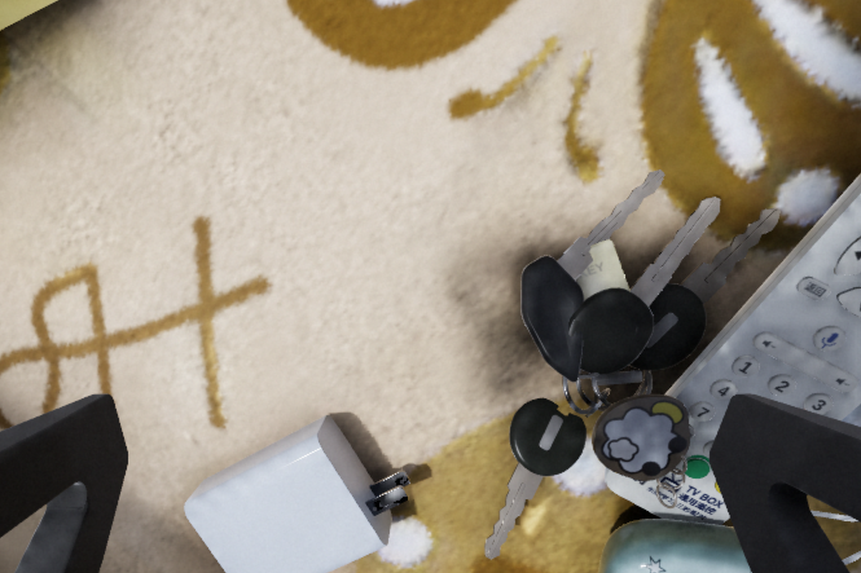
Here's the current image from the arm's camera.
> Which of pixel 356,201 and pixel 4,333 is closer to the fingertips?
pixel 356,201
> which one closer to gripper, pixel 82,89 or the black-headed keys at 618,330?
the black-headed keys at 618,330
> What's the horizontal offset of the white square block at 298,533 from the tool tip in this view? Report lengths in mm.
left by 34 millimeters
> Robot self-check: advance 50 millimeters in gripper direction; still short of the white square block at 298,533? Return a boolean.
true
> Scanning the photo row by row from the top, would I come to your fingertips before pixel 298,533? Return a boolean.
true
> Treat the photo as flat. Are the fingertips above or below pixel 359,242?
below
